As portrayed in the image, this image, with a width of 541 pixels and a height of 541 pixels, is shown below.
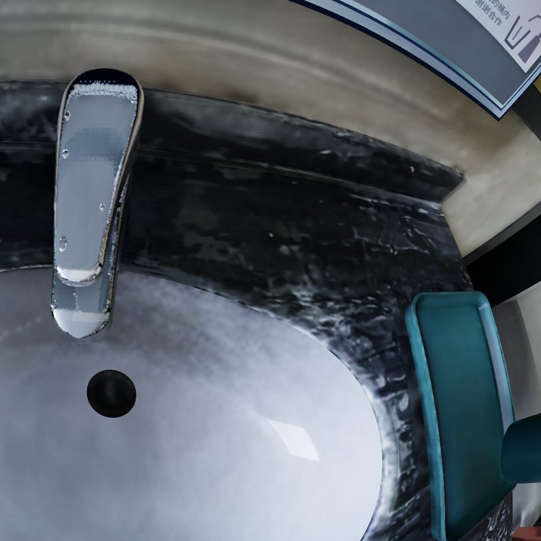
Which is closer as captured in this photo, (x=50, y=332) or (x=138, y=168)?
(x=138, y=168)

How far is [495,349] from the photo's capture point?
0.349m

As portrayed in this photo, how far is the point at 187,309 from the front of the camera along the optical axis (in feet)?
0.956

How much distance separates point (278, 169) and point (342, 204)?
86 millimetres

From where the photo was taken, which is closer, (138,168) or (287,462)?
(138,168)

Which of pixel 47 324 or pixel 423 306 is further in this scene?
pixel 423 306

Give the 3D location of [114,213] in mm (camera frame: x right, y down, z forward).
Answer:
(-69, -25, 125)

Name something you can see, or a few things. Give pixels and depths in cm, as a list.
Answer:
- dark teal cup (523, 439): 18.3 cm
- teal tray (455, 381): 30.8 cm
- silver tap lever (87, 226): 11.5 cm

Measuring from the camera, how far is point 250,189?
1.007ft

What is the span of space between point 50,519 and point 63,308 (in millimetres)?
289

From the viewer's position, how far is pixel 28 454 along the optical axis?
0.234m

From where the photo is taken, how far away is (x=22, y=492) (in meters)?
0.202

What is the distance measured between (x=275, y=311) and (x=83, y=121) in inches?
8.14

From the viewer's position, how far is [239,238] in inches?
10.83

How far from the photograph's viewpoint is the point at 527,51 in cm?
15.8

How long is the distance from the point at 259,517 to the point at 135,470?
0.150m

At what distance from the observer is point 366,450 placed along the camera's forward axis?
0.908ft

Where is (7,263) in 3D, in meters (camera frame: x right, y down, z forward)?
(-0.206, 0.000, 0.185)
